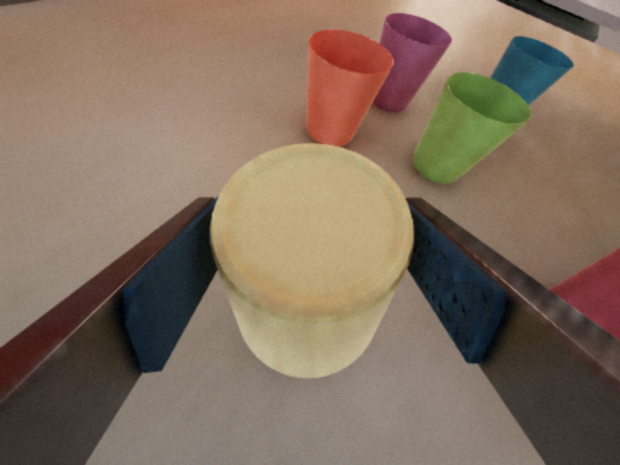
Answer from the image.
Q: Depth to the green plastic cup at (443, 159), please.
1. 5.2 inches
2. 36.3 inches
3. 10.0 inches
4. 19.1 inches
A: 3
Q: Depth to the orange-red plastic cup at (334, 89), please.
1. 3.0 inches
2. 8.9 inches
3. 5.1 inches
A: 2
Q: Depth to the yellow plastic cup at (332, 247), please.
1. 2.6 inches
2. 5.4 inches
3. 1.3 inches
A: 1
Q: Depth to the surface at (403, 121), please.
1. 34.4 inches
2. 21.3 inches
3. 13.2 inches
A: 3
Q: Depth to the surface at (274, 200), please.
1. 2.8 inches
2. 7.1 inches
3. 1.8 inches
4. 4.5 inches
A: 1
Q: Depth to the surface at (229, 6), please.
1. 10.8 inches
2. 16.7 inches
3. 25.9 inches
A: 2
